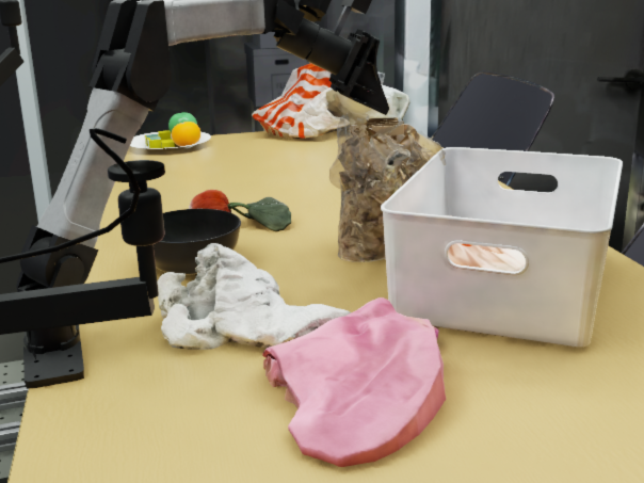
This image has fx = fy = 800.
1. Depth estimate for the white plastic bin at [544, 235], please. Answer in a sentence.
Along the camera's viewing axis, the white plastic bin at [544, 235] is 961 millimetres out.
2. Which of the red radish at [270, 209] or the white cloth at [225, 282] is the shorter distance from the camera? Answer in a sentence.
From the camera's viewpoint, the closer of the red radish at [270, 209] and the white cloth at [225, 282] is the white cloth.
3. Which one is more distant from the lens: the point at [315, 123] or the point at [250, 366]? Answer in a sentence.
In terms of distance to the camera, between the point at [315, 123] and the point at [250, 366] the larger belongs to the point at [315, 123].
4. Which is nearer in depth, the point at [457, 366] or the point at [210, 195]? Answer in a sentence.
For the point at [457, 366] versus the point at [210, 195], closer to the camera is the point at [457, 366].
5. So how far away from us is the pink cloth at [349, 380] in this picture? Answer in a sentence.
The camera sees the pink cloth at [349, 380] at a depth of 864 millimetres.
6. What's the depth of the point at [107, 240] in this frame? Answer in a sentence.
The camera sees the point at [107, 240] at a depth of 1438 millimetres.
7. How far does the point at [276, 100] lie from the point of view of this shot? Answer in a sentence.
The camera sees the point at [276, 100] at a depth of 2243 millimetres.
